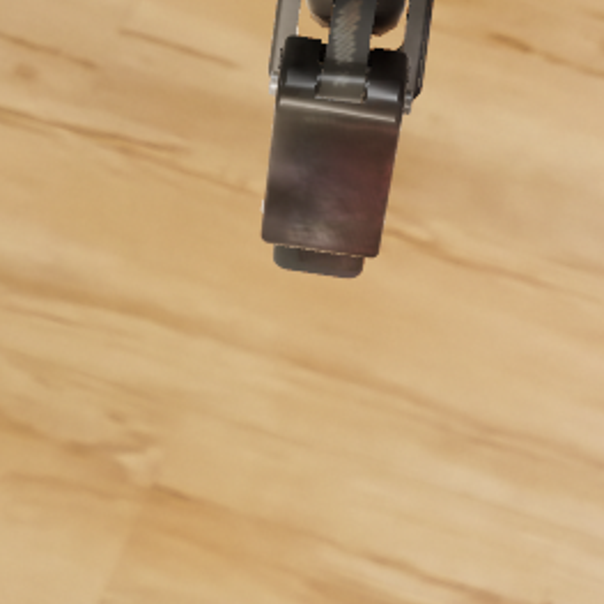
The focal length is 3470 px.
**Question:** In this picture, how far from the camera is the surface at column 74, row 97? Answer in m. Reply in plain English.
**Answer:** It's about 2.14 m away.

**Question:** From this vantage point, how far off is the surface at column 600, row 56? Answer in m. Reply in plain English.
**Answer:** 2.15 m from the camera.

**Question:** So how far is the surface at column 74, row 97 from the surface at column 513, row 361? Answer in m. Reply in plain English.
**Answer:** Somewhere around 0.33 m.

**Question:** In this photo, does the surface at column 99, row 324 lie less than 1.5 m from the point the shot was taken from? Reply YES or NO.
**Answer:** NO

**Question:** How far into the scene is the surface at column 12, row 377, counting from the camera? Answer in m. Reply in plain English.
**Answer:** That's 2.04 m.

